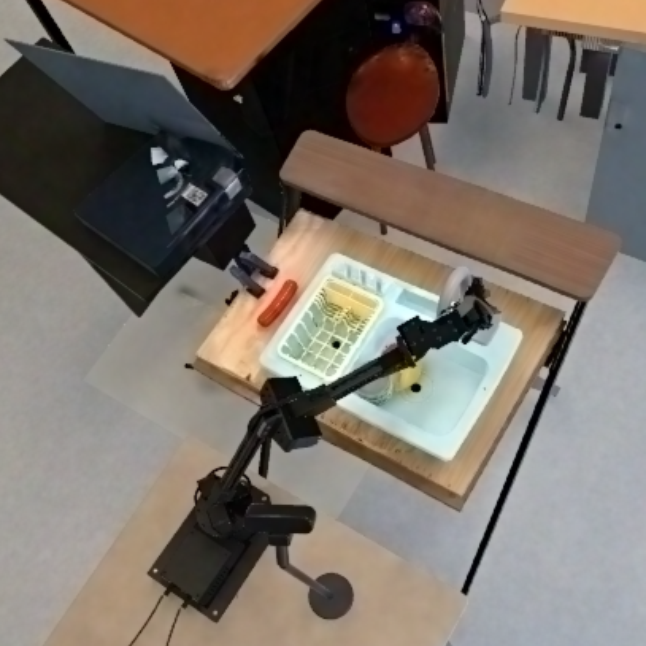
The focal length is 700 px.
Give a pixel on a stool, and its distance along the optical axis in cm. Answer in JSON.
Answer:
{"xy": [389, 97], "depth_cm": 202.4}

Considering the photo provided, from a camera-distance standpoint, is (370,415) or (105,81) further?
(105,81)

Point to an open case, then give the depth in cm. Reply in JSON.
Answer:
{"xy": [184, 167], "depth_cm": 168.0}

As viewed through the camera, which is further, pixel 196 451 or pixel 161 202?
pixel 161 202

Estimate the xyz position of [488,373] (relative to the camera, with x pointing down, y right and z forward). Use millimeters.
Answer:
(83, 272, 1150)

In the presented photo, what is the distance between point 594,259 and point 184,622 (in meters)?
0.931

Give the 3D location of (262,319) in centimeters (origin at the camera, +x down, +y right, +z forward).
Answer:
(-0.5, -11.6, 136.6)

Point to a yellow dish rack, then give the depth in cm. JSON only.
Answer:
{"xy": [365, 303], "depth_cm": 128.2}

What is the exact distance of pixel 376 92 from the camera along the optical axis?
2.043 m

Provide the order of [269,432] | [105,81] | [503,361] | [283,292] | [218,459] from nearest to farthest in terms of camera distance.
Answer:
[269,432]
[503,361]
[218,459]
[283,292]
[105,81]

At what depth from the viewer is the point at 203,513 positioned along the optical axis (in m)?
1.155

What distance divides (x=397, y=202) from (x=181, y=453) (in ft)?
2.033

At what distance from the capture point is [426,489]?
3.844 ft

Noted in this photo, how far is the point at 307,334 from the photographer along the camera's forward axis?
4.256ft

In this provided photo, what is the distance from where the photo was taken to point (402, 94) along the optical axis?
79.52 inches

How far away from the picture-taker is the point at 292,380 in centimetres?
100.3

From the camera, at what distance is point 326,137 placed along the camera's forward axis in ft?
4.791

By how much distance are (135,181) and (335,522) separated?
3.204ft

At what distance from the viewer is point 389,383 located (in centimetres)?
119.4

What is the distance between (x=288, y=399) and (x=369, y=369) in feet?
0.396
